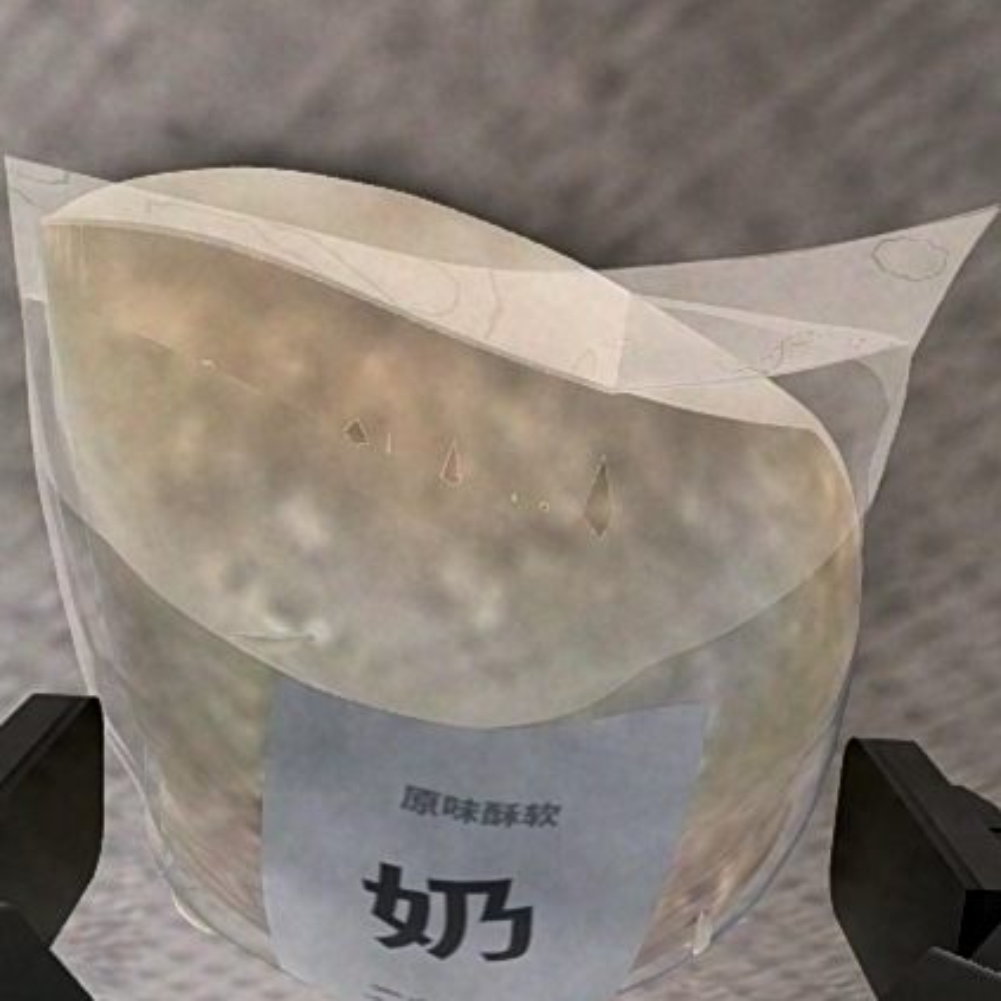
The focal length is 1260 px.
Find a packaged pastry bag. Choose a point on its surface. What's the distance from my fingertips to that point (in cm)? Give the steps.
Where the fingertips would meet: at (473, 773), depth ≈ 15.2 cm
Packaged pastry bag: at (365, 611), depth ≈ 11.5 cm
Ahead = object depth - fingertip depth = 11.5 - 15.2 = -3.7 cm
Right of the fingertips ≈ -0.9 cm
Down from the fingertips ≈ -2.3 cm
Distance = √(ahead² + right² + down²) = √((-3.7)² + (-0.9)² + (-2.3)²) = 4.4 cm
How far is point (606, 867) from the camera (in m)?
0.136
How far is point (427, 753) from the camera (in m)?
0.121
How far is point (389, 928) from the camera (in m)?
0.142
